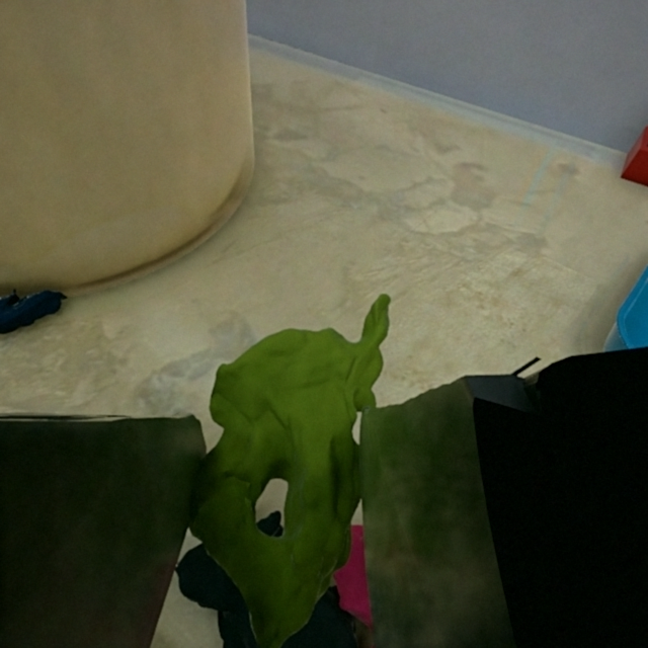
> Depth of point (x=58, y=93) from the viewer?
The camera is 13.7 centimeters from point (x=58, y=93).
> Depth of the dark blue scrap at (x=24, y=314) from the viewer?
The camera is 18.5 centimeters from the dark blue scrap at (x=24, y=314).
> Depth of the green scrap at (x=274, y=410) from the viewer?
The camera is 8.4 centimeters from the green scrap at (x=274, y=410).
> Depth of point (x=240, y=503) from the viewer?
The camera is 7.6 centimeters from point (x=240, y=503).
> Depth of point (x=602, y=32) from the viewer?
The camera is 27.1 centimeters from point (x=602, y=32).
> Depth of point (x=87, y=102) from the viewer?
The camera is 14.3 centimeters from point (x=87, y=102).
